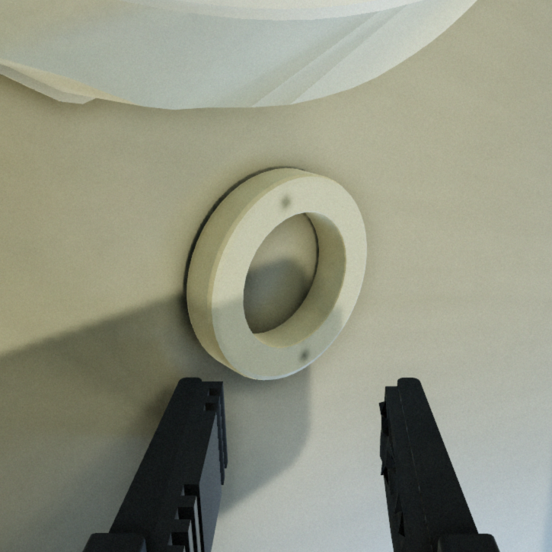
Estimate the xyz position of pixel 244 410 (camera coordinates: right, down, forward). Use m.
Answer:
(-0.006, 0.026, 0.128)

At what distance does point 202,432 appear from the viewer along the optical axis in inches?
3.82

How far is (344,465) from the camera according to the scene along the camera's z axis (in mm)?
158

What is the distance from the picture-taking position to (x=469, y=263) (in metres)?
0.17

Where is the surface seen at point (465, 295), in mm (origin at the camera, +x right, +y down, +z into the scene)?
(51, 5, 175)

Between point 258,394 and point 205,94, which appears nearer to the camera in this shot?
point 205,94

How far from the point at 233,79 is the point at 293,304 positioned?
72 mm

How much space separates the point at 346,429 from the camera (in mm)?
154

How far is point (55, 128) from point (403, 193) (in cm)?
8.0

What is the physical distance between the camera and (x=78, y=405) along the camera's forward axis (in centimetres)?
10.3

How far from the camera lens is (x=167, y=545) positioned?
0.256ft

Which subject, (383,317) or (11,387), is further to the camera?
(383,317)

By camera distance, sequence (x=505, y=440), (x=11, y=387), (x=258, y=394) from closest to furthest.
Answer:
(x=11, y=387) → (x=258, y=394) → (x=505, y=440)

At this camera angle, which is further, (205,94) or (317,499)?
(317,499)

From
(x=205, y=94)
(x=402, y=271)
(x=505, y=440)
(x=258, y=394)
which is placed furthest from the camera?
(x=505, y=440)

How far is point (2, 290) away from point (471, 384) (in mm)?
143

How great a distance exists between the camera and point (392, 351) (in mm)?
158

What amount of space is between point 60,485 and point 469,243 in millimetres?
113

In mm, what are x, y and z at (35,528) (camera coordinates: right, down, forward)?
(-37, 38, 104)

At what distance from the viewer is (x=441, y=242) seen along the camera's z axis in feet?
0.52

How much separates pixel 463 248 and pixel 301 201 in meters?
0.07

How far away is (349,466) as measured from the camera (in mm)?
160

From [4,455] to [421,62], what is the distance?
105 mm
